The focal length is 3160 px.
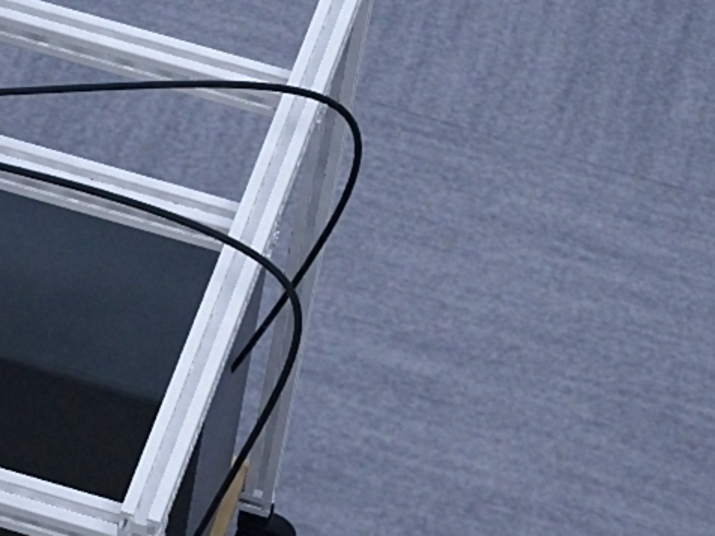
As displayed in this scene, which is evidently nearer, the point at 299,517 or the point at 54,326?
the point at 54,326

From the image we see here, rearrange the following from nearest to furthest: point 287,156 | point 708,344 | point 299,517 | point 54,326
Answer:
point 287,156, point 54,326, point 299,517, point 708,344

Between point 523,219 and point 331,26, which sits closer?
point 331,26

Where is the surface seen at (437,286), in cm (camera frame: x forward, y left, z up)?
(242.0, -6.2, -1.4)

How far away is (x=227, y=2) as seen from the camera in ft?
8.52

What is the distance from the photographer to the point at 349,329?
2378mm

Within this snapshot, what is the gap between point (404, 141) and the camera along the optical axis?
251.9 centimetres

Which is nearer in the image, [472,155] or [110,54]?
[110,54]

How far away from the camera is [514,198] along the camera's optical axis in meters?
2.49

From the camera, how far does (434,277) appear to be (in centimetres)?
242.6

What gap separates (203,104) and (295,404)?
0.31 meters

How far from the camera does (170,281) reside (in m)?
1.92

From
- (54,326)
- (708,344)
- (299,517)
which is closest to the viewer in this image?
(54,326)

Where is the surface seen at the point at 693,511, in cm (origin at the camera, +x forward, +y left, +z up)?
(230.8, -24.5, -17.8)

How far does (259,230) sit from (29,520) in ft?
0.67

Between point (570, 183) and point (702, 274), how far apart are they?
13.1 centimetres

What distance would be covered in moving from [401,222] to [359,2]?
2.343ft

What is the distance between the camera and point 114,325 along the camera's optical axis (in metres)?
1.89

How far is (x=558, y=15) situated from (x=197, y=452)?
2.836ft

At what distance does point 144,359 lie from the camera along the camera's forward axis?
1.87 meters

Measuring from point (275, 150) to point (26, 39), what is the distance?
0.547 ft

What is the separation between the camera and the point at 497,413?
2344mm

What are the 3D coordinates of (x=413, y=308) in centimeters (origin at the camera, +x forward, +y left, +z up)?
(240.2, -4.3, -3.1)
